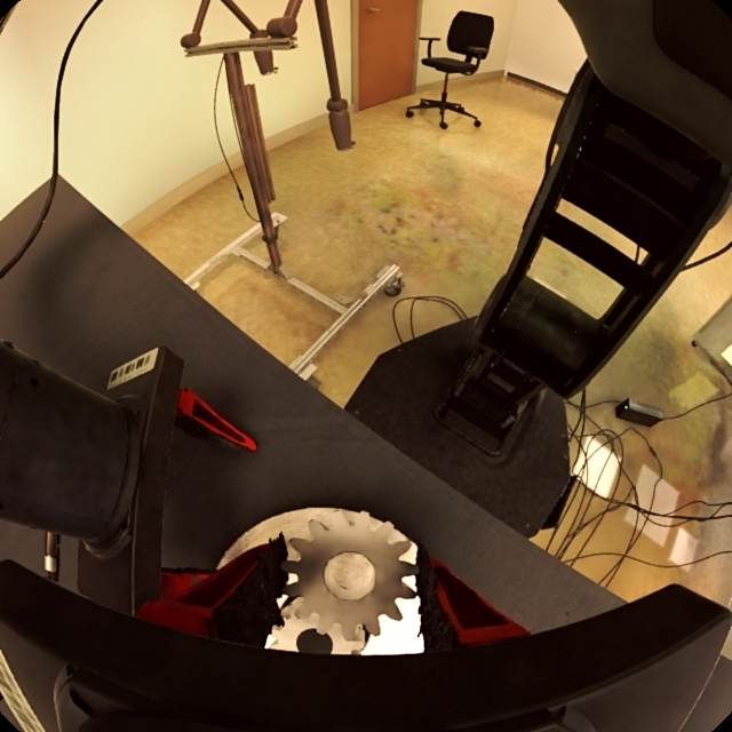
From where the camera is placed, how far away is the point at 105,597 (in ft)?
0.264

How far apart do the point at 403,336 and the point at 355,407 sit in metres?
0.561

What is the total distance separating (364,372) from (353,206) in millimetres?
1038

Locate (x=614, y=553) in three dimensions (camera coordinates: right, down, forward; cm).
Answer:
(89.6, 67.4, 89.6)

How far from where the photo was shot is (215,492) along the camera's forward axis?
0.630 feet

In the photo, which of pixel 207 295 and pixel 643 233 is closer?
pixel 643 233

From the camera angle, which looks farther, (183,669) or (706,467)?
(706,467)

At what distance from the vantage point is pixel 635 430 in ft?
3.653

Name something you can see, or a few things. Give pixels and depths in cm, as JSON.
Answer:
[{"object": "charger", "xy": [630, 412], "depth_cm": 109.4}, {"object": "metal gear", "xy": [381, 553], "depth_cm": 9.4}]

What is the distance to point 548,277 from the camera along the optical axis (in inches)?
60.42

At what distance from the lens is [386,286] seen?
1.353 m

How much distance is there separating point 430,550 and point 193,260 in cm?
178.8

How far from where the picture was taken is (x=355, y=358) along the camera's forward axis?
128.6cm

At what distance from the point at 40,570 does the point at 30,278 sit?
1.228 ft

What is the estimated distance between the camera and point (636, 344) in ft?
4.415

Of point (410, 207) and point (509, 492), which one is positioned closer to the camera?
point (509, 492)

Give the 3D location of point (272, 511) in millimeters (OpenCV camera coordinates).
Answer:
(-55, 86, 188)

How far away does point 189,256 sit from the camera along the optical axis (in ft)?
5.198
